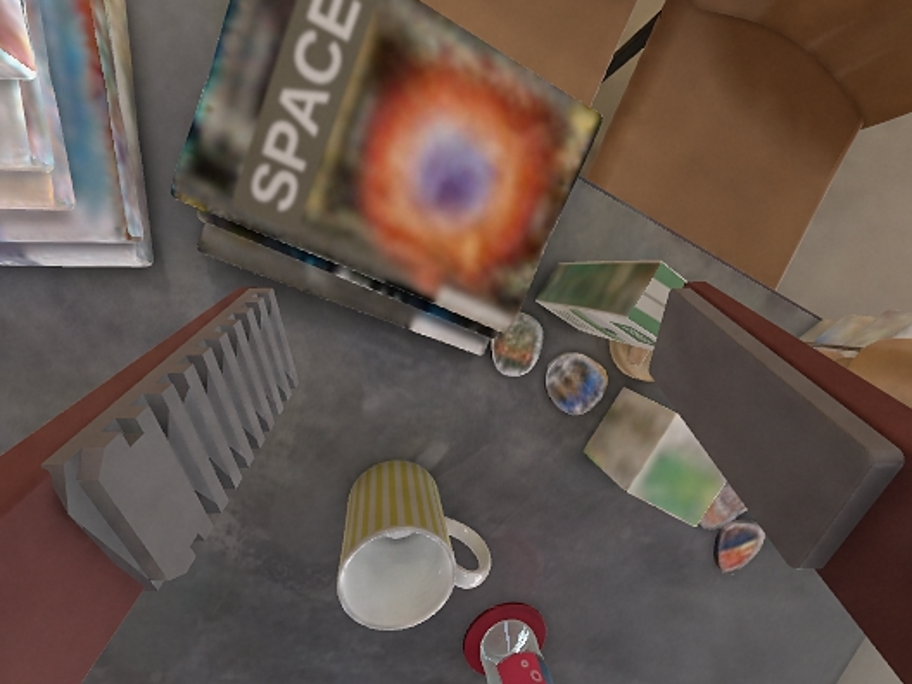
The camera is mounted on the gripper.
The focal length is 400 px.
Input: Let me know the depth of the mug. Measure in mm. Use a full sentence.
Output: The depth of the mug is 318 millimeters.
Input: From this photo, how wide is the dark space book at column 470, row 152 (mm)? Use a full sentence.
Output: Width-wise, the dark space book at column 470, row 152 comes in at 228 millimeters.
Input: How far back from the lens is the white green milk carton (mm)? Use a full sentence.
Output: From the look of it, the white green milk carton is 224 millimeters from the camera.
